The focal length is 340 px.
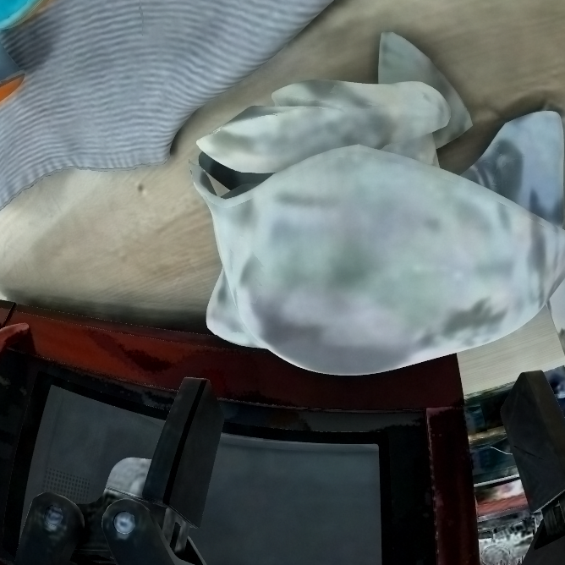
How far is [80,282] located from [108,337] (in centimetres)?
6.7

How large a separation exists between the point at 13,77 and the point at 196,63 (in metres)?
0.092

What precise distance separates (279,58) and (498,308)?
0.128m

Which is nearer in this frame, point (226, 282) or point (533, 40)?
point (533, 40)

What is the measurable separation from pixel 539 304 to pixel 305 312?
104 millimetres

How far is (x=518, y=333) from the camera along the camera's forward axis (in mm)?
251

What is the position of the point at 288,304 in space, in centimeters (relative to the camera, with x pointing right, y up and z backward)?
(0.2, -0.6, -9.8)

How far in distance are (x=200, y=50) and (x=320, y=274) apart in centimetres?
9.3

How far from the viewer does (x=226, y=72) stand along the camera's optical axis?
0.331 feet

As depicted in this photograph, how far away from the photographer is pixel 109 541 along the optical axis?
0.049 m

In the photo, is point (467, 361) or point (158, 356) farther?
point (467, 361)

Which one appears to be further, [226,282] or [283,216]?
[226,282]

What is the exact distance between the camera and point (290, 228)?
0.090 meters

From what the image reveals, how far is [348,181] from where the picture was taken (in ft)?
0.270

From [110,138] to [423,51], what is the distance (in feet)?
0.485

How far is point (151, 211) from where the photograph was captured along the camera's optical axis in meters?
0.186

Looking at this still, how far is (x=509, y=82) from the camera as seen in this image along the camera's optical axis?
0.099 m

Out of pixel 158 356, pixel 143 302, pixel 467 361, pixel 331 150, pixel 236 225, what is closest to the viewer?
pixel 331 150

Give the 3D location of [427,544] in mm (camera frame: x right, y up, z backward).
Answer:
(65, -139, -130)

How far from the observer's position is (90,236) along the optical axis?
213mm

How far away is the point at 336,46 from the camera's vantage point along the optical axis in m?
0.104

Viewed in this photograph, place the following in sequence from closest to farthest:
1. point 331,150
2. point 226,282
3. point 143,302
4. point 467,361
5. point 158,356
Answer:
point 331,150, point 226,282, point 158,356, point 143,302, point 467,361

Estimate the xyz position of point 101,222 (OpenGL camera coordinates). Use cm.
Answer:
(-11.9, 3.5, -20.0)
